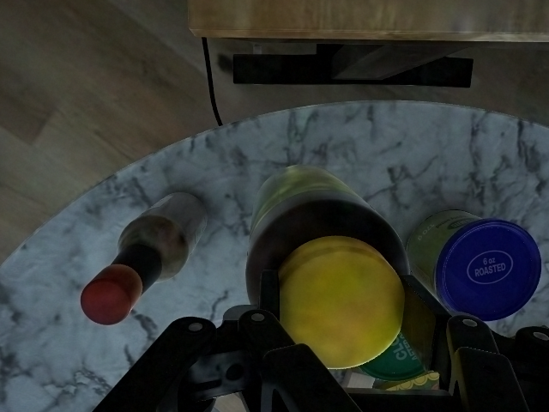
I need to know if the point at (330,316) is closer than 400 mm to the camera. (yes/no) yes
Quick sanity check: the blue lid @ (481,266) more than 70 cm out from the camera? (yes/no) no
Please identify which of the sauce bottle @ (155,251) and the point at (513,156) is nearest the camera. the sauce bottle @ (155,251)
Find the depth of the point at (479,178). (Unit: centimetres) 36.0 cm
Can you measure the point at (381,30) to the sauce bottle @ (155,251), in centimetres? 28.7 cm
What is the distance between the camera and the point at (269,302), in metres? 0.129 m
